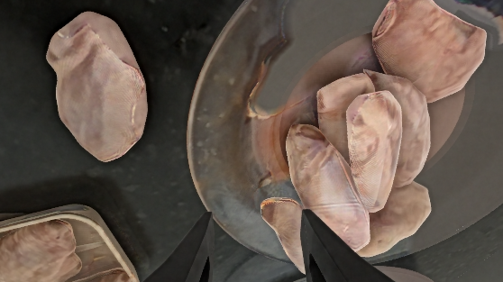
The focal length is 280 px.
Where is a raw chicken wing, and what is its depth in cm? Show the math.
Pixel: (91, 66)
Endpoints: (68, 22), (126, 152)
Apparent size = √((126 − 68)² + (152 − 22)²) = 142 px
Physical size ≈ 7.3 cm
Depth = focal length × physical size / apparent size = 280 × 7.3 / 142 = 14.4 cm
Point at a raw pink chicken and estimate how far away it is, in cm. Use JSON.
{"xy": [428, 56], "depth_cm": 15.0}
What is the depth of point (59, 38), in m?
0.132
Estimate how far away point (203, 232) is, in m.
0.086
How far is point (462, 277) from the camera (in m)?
0.308
